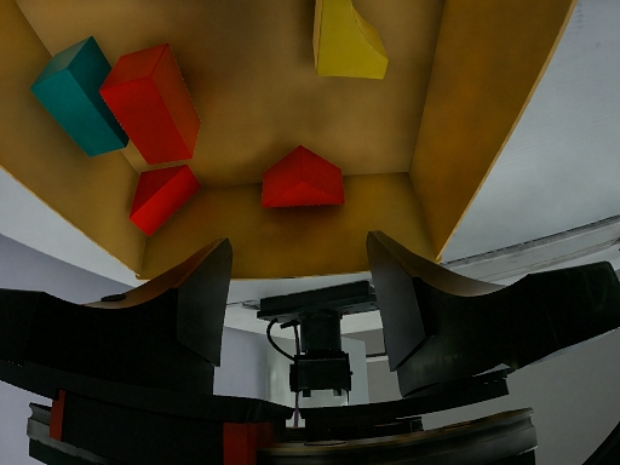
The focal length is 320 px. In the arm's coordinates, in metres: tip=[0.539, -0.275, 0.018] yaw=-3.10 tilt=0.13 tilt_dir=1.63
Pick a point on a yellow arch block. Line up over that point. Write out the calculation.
Yellow arch block: at (345, 44)
Spot straight below the gripper: (297, 141)
Gap right in the picture ≈ 0.021 m
Gap up in the picture ≈ 0.075 m
Picture right, in the arm's axes = (cos(yaw), sin(yaw)) = (cos(-3.10), sin(-3.10)) = (-0.999, -0.042)
Picture up, in the arm's axes = (-sin(yaw), cos(yaw)) = (0.042, -0.999)
Move = gap right · picture right + gap up · picture up = 0.021 · (-0.999, -0.042) + 0.075 · (0.042, -0.999) = (-0.018, -0.076) m
New position = tip + move = (0.539, -0.275) + (-0.018, -0.076) = (0.521, -0.351) m
Length of the move = √((-0.018)² + (-0.076)²) = 0.078 m
Lined up to begin with (within 0.02 m)? 0.078 ≥ 0.02, so no
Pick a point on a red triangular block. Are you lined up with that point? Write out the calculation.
Red triangular block: at (311, 183)
Spot straight below the gripper: (297, 141)
Gap right in the picture ≈ 0.007 m
Gap up in the picture ≈ -0.007 m
Picture right, in the arm's axes = (cos(yaw), sin(yaw)) = (cos(-3.10), sin(-3.10)) = (-0.999, -0.042)
Picture up, in the arm's axes = (-sin(yaw), cos(yaw)) = (0.042, -0.999)
Move = gap right · picture right + gap up · picture up = 0.007 · (-0.999, -0.042) + (-0.007) · (0.042, -0.999) = (-0.007, 0.007) m
New position = tip + move = (0.539, -0.275) + (-0.007, 0.007) = (0.532, -0.268) m
Length of the move = √((-0.007)² + 0.007²) = 0.010 m
Lined up (within 0.02 m)? 0.010 < 0.02, so yes
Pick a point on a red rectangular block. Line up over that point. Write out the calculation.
Red rectangular block: at (158, 133)
Spot straight below the gripper: (297, 141)
Gap right in the picture ≈ -0.058 m
Gap up in the picture ≈ 0.042 m
Picture right, in the arm's axes = (cos(yaw), sin(yaw)) = (cos(-3.10), sin(-3.10)) = (-0.999, -0.042)
Picture up, in the arm's axes = (-sin(yaw), cos(yaw)) = (0.042, -0.999)
Move = gap right · picture right + gap up · picture up = -0.058 · (-0.999, -0.042) + 0.042 · (0.042, -0.999) = (0.060, -0.040) m
New position = tip + move = (0.539, -0.275) + (0.060, -0.040) = (0.599, -0.315) m
Length of the move = √(0.060² + (-0.040)²) = 0.072 m
Lined up to begin with (within 0.02 m)? 0.072 ≥ 0.02, so no
